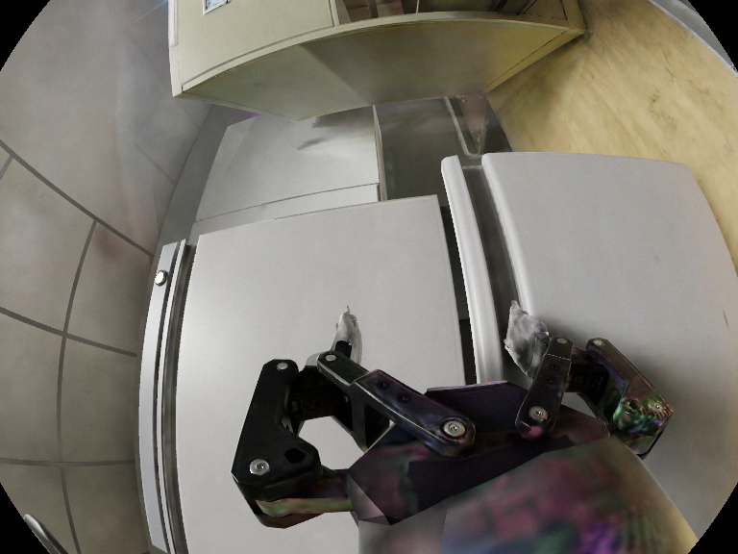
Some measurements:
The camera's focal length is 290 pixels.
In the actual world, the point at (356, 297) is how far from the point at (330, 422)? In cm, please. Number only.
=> 10.1
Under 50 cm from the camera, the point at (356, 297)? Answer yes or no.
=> Yes
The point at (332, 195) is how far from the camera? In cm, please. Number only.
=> 92.9
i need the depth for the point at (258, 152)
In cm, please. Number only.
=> 110.2
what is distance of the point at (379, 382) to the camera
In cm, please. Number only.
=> 8.8
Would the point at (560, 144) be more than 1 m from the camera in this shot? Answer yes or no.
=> No
